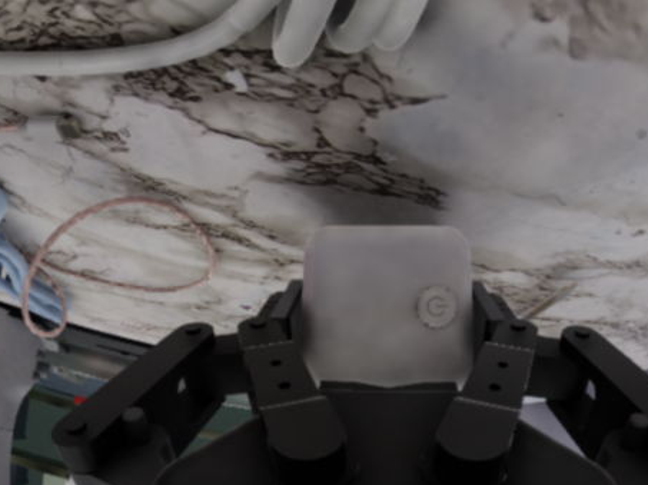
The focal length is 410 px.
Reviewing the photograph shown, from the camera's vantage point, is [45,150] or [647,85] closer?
[647,85]

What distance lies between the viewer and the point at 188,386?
11.1 cm

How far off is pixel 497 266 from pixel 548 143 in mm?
94

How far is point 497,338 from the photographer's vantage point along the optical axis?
0.329ft

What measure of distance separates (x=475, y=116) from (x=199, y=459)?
113mm

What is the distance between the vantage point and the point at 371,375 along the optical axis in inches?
4.87

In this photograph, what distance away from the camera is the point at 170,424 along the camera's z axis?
0.297 ft

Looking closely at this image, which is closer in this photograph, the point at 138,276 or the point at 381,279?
the point at 381,279

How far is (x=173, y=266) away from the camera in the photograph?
0.754ft

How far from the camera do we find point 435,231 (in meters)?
0.134

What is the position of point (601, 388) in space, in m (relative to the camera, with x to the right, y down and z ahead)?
(0.066, 0.035, 0.078)

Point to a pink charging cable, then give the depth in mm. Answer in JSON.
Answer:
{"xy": [82, 215], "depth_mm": 143}

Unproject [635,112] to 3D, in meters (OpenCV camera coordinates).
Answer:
(0.097, -0.042, 0.098)

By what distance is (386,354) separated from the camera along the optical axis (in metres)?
0.125

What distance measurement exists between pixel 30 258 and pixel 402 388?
0.265m

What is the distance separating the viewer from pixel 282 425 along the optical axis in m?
0.062

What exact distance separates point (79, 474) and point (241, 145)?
0.355 ft

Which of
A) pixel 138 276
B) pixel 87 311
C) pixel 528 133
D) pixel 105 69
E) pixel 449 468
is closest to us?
pixel 449 468
